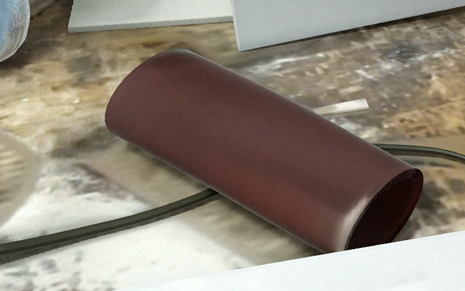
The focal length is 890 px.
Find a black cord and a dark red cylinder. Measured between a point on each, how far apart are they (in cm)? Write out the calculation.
Black cord: at (72, 233), depth ≈ 28.9 cm
Dark red cylinder: at (258, 168), depth ≈ 27.9 cm
Gap across the image ≈ 6.4 cm
Depth gap = 28.9 - 27.9 = 1.0 cm
Straight-line distance = √(gap across the image² + depth gap²) = √(6.4² + 1.0²) = 6.5 cm
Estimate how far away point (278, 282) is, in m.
0.23
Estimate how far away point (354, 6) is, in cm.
37.9
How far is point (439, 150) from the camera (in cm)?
31.4
